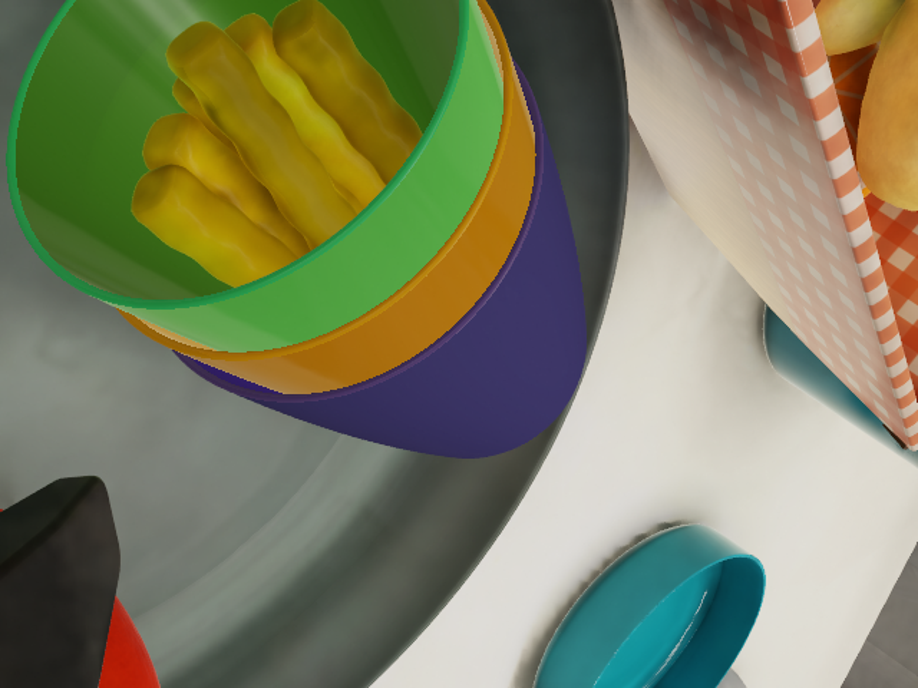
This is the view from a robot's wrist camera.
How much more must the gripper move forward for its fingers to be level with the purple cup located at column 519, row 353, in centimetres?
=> 8.3
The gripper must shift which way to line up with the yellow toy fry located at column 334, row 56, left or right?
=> left
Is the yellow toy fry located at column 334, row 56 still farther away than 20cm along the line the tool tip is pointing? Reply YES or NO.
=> NO
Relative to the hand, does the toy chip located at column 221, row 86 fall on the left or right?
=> left
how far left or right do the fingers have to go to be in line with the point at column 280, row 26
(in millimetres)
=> left by 35
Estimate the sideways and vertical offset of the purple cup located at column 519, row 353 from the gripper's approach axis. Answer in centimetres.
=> right by 0.6 / down by 2.1
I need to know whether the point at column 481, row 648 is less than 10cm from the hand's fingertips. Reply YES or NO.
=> NO
